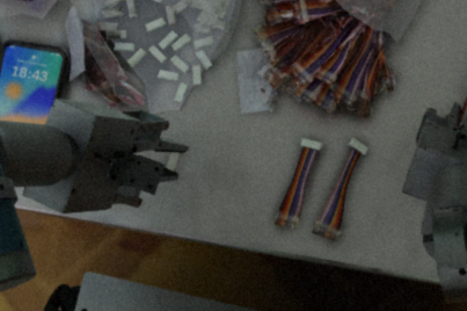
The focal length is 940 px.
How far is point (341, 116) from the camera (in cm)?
97.6
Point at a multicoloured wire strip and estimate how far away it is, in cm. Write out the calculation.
Location: (285, 216)
Opposite edges: (285, 226), (306, 147)
Apparent span = sqrt((306 - 285)**2 + (226 - 147)**2) = 82 px
Physical span ~ 8.4 cm
Distance from the camera = focal length * physical span / apparent span = 940 * 8.4 / 82 = 96.3 cm
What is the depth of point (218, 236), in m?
0.97
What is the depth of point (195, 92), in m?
0.99
